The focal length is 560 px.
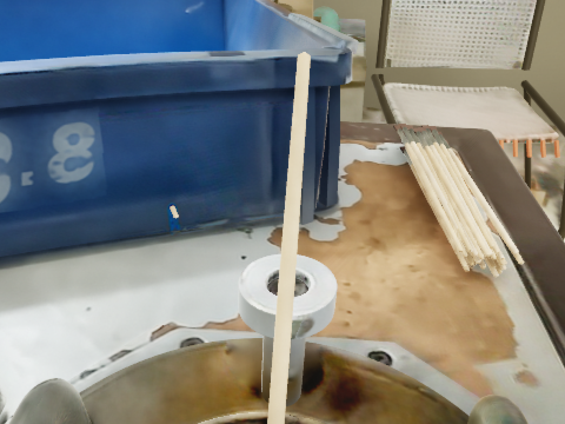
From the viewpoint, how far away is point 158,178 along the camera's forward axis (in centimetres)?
38.7

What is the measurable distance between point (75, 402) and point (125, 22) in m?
0.477

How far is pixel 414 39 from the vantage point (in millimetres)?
1735

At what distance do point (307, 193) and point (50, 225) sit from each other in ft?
0.590

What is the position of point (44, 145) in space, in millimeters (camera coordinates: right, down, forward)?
(-150, -42, 353)

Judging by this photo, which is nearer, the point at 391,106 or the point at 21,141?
the point at 21,141

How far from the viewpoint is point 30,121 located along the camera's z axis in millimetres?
342

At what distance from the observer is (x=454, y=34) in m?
1.715

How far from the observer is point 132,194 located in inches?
15.26

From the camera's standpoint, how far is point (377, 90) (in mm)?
1689

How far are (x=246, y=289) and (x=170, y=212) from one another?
0.203 m

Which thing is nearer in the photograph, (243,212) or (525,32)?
(243,212)

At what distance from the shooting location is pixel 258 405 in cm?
24.0

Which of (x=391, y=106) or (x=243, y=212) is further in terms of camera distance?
(x=391, y=106)

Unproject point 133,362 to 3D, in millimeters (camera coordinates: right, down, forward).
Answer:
(-81, 81, 304)

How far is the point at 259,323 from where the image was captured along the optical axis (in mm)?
206

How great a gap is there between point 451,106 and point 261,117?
4.395ft
